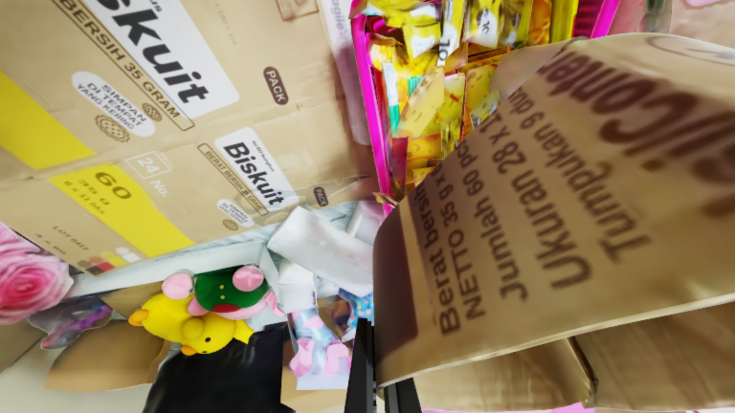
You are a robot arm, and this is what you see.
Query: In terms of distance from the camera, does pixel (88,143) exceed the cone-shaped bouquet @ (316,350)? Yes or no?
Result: No
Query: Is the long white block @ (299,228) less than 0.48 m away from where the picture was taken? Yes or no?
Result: Yes
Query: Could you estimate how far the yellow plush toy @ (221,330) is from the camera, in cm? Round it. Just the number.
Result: 37
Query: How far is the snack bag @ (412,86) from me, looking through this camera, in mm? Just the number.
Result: 198
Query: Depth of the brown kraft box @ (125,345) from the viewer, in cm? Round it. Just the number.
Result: 37
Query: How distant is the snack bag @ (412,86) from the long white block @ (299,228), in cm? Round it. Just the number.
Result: 22
